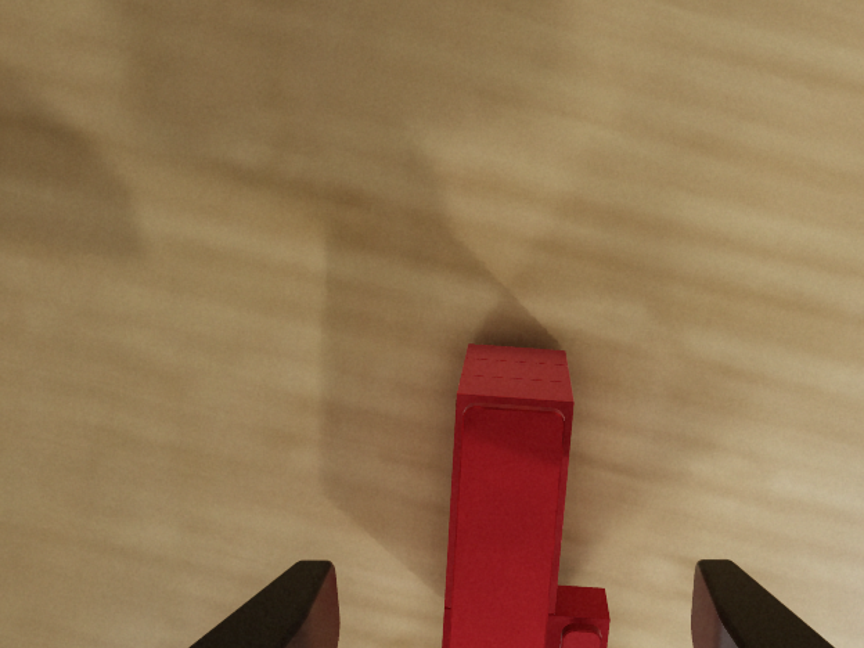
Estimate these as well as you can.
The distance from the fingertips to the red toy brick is 2.2 cm.
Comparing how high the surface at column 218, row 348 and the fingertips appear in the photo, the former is higher.
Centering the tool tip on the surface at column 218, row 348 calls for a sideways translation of 4.9 cm to the left.
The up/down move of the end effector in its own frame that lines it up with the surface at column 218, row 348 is 1.2 cm up.
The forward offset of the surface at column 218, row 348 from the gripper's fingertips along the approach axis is 5.1 cm.
